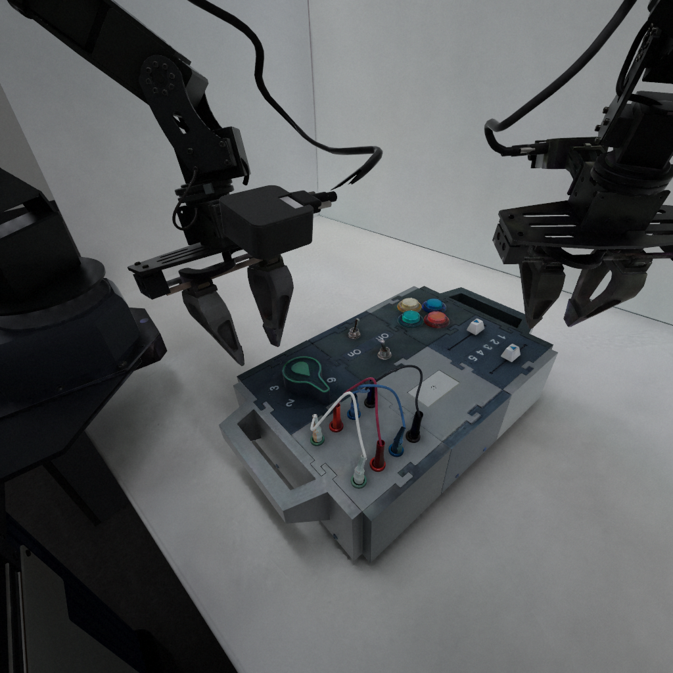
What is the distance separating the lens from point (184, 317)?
2.267 ft

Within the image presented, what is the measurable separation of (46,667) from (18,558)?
0.123 meters

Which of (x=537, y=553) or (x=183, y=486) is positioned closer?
(x=537, y=553)

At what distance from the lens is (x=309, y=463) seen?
33.6 cm

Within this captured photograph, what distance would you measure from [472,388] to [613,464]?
18.6 cm

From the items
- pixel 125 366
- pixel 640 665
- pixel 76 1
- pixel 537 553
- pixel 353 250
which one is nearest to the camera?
pixel 76 1

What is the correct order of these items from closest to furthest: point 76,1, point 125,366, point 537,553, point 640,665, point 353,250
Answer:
point 76,1 < point 640,665 < point 537,553 < point 125,366 < point 353,250

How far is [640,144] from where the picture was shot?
24.7cm

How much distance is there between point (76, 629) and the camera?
0.471 metres

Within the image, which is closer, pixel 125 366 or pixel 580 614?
pixel 580 614

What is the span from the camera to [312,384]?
1.269 ft

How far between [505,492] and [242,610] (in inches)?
10.92

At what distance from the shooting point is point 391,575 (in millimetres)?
341

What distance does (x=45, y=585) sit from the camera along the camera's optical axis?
0.448 metres

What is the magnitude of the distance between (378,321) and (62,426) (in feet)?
1.190

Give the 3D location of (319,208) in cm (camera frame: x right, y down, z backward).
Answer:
(-1.2, -9.0, -26.7)

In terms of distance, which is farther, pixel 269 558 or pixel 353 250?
pixel 353 250

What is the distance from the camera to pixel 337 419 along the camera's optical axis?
13.99 inches

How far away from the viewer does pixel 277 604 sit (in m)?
0.327

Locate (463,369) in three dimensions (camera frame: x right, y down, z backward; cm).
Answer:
(14.2, 3.7, -42.5)

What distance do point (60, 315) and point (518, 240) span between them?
1.410 feet

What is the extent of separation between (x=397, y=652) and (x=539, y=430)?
28.9cm

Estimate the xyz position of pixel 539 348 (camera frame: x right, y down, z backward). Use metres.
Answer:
(0.240, 0.014, -0.448)
